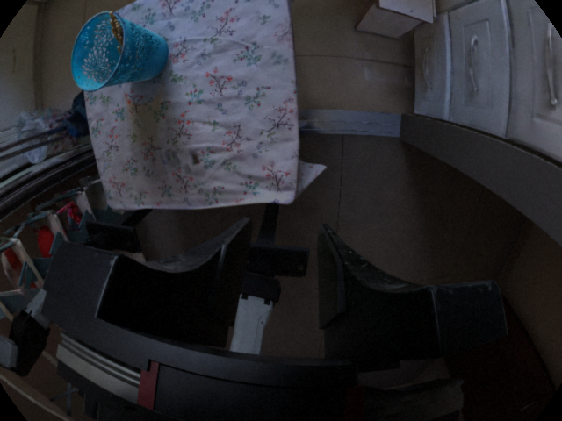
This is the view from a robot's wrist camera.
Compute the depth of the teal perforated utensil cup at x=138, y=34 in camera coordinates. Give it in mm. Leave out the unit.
222
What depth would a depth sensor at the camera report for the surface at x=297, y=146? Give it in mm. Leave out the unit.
405
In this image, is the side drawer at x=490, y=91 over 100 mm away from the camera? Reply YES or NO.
YES.
